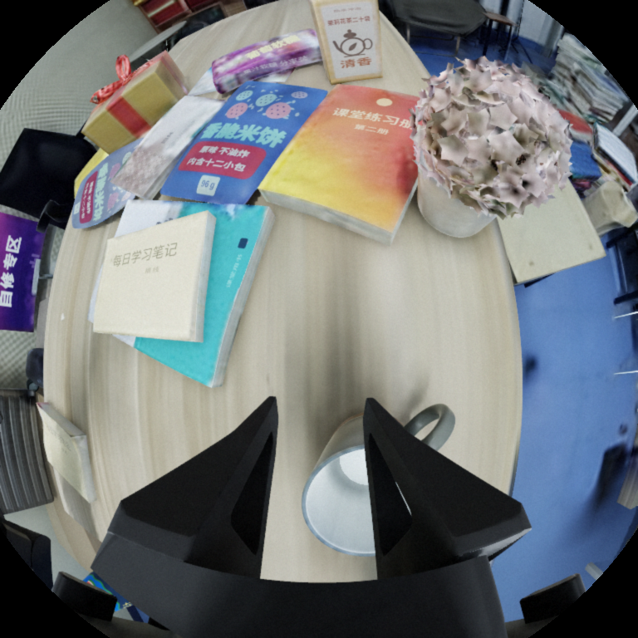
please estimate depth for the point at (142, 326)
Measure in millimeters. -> 244 millimeters
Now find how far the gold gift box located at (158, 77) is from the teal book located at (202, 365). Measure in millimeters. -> 512 millimeters
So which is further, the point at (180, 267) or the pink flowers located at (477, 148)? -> the point at (180, 267)
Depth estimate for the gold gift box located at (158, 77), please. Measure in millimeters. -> 264 millimeters
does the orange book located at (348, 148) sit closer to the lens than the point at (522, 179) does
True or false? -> false
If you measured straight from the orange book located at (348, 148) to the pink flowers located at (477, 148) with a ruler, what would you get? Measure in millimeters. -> 176 millimeters
